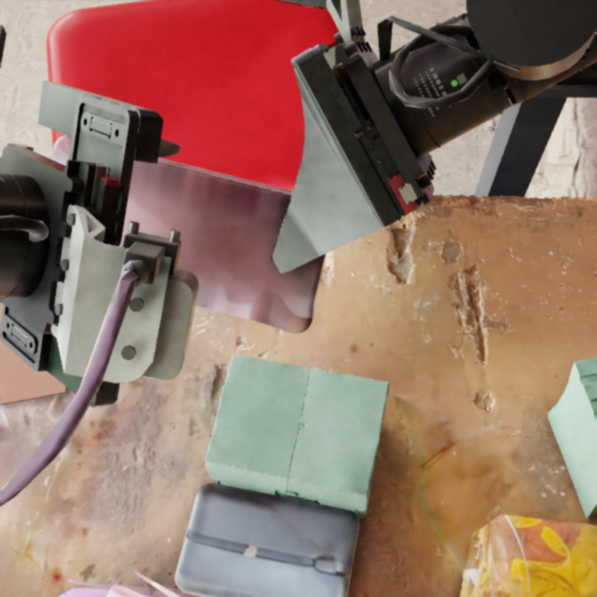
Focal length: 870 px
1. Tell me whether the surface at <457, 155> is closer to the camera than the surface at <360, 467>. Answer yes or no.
no
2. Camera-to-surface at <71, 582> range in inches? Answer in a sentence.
The camera is 23.9 inches from the surface at <71, 582>.
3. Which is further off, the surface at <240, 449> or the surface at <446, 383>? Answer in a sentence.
The surface at <446, 383> sits farther back.
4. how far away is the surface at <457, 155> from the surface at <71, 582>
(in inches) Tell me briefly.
Somewhere around 47.7 inches.
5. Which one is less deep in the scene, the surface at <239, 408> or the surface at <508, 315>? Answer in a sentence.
That's the surface at <239, 408>.
